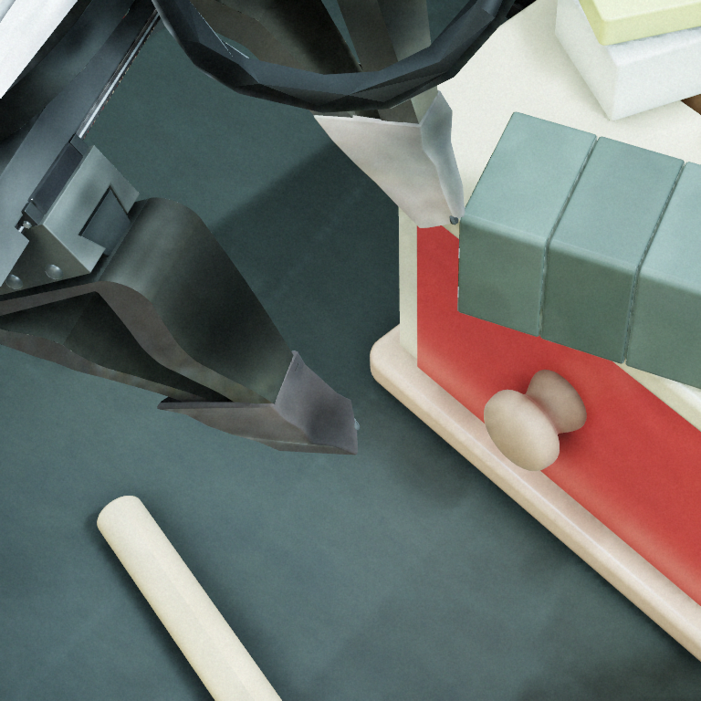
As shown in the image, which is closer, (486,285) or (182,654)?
(486,285)

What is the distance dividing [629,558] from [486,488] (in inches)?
2.01

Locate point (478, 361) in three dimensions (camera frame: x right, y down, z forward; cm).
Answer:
(3.7, 0.3, 56.6)

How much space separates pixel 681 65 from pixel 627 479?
11.2 cm

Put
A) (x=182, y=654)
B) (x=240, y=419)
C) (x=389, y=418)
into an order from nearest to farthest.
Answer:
(x=240, y=419) → (x=182, y=654) → (x=389, y=418)

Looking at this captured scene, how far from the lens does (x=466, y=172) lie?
51.7cm

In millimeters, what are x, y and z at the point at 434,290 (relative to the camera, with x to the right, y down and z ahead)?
(24, -17, 561)

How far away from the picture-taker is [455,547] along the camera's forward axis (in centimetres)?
57.7

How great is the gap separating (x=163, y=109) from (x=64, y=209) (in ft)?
1.152

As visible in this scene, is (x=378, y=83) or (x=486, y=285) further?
(x=486, y=285)

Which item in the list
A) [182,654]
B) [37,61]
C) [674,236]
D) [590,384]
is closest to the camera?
[37,61]

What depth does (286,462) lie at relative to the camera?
1.956 ft

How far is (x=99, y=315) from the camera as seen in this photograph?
0.378m

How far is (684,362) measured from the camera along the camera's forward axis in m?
0.467

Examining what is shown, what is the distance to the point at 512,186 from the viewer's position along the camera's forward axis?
46.5cm

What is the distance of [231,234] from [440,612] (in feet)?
0.512

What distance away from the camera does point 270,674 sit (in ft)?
1.818

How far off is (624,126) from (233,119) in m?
0.193

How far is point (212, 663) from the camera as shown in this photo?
538 mm

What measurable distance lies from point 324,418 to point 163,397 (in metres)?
0.226

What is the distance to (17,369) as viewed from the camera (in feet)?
2.032

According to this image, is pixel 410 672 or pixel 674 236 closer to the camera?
pixel 674 236

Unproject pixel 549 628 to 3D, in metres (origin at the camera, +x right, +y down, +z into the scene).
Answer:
(0.056, 0.079, 0.561)
